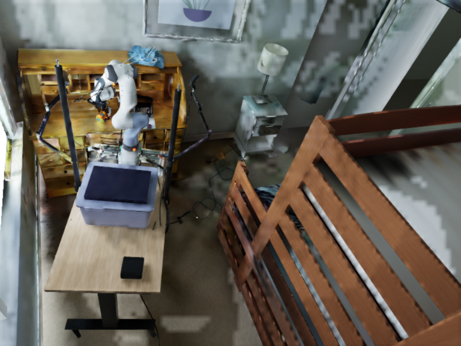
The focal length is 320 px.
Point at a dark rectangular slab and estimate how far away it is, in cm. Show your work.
Pixel: (105, 182)
Endpoints: (88, 182), (148, 187)
Size in the image = √((148 - 88)² + (187 - 182)²) = 60 px
Actual size ≈ 35.9 cm
Distance = focal length × actual size / size in the image = 320 × 35.9 / 60 = 191.5 cm
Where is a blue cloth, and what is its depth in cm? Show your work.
Pixel: (142, 51)
Endpoints: (127, 53), (164, 59)
Size in the image = √((164 - 127)² + (59 - 53)²) = 37 px
Actual size ≈ 30.7 cm
Distance = focal length × actual size / size in the image = 320 × 30.7 / 37 = 265.5 cm
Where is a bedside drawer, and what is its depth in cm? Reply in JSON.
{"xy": [259, 131], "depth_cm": 362.1}
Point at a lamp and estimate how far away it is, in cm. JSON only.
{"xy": [268, 66], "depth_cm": 320.5}
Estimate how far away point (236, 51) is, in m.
3.246
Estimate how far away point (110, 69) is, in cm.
206.6
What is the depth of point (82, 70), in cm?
252.0
